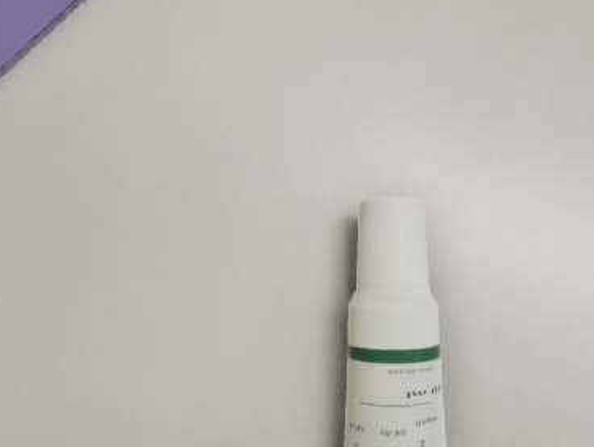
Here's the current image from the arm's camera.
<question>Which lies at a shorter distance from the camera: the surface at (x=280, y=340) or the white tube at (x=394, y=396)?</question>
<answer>The white tube at (x=394, y=396).</answer>
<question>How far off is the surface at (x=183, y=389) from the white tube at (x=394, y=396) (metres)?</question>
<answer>0.059 metres.</answer>
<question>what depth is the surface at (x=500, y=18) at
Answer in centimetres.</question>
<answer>13.6 centimetres.</answer>
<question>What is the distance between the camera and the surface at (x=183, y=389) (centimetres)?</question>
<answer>13.7 centimetres.</answer>
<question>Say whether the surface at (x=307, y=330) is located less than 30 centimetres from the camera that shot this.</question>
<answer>Yes.</answer>
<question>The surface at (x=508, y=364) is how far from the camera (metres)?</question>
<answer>0.122 metres.</answer>
